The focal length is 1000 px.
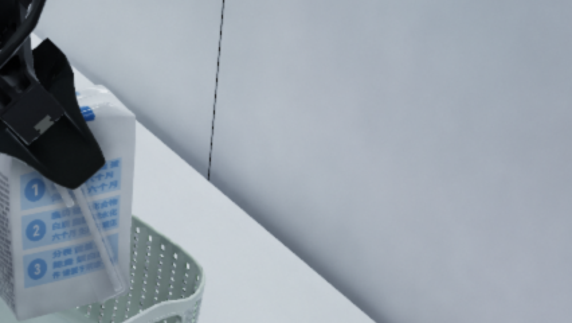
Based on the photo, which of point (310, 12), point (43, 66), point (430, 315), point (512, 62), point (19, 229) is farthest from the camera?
point (310, 12)

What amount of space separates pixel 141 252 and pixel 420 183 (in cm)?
17.5

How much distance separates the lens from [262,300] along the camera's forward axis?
0.69m

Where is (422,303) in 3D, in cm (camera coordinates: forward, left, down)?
(64.0, -8.7, 9.0)

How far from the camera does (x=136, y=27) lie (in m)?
0.90

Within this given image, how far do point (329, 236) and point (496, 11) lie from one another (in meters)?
0.23

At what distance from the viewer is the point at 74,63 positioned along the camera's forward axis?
1020 mm

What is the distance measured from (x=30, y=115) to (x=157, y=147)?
0.47 metres

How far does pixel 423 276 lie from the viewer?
63.3 centimetres

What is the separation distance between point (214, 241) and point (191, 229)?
0.90 inches

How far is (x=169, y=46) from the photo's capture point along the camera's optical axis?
856 mm

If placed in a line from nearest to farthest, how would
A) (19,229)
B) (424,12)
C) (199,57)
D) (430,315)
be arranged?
(19,229) → (424,12) → (430,315) → (199,57)

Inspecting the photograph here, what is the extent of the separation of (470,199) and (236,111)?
257mm

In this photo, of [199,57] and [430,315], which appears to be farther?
[199,57]

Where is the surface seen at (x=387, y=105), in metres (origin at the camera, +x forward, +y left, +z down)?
(0.629, -0.064, -0.035)

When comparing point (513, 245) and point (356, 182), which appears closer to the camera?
point (513, 245)

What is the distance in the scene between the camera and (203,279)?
53.8 cm

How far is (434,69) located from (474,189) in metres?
0.07

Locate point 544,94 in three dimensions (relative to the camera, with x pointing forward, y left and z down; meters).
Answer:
(0.523, -0.135, -0.035)

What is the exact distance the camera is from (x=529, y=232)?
21.70 inches

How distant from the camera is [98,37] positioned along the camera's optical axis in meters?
0.97

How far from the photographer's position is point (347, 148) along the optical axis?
673 mm

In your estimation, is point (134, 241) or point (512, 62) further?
point (134, 241)
